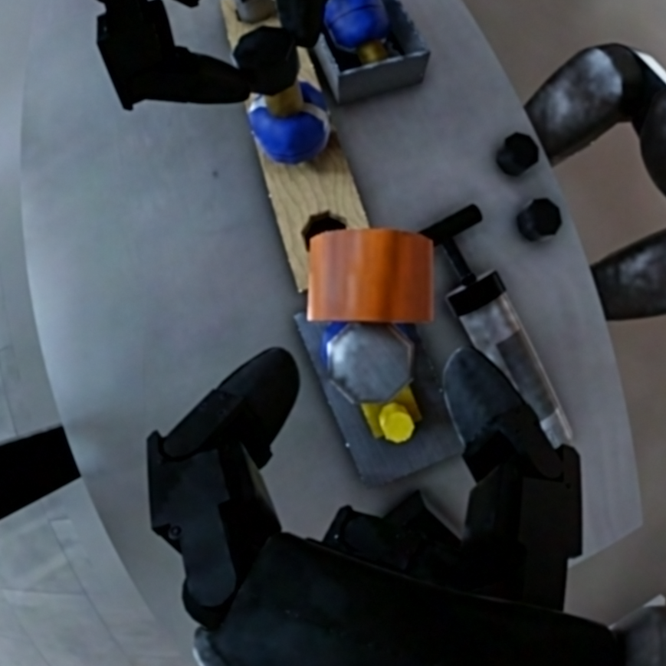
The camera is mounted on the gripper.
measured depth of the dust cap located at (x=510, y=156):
25 cm.
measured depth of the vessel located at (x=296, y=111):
20 cm.
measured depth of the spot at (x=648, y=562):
98 cm.
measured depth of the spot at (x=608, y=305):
42 cm.
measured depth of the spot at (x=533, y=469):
10 cm.
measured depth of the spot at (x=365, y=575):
6 cm.
